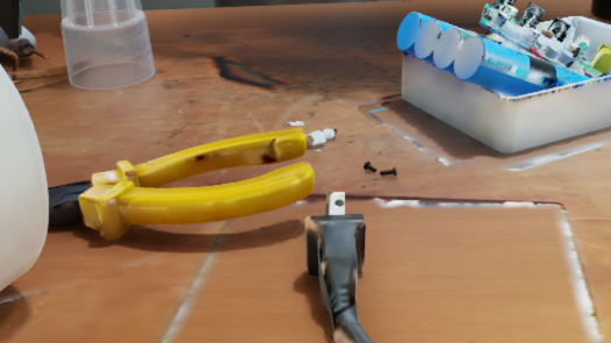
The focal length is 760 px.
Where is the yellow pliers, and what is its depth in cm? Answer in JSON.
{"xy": [79, 201], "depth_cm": 27.5}
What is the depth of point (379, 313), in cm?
22.9
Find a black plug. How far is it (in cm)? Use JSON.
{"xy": [340, 241], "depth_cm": 23.1}
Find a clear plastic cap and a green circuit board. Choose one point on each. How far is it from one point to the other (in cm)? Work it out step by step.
Clear plastic cap: pixel (114, 57), depth ~ 41.1 cm
Green circuit board: pixel (550, 49), depth ~ 37.0 cm
Difference in the image plane ~ 22.2 cm
Depth difference = 41.1 - 37.0 = 4.1 cm
Straight-line distance = sqrt(difference in the image plane**2 + depth difference**2) = sqrt(22.2**2 + 4.1**2) = 22.6 cm
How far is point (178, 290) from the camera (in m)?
0.24
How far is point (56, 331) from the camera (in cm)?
22.7
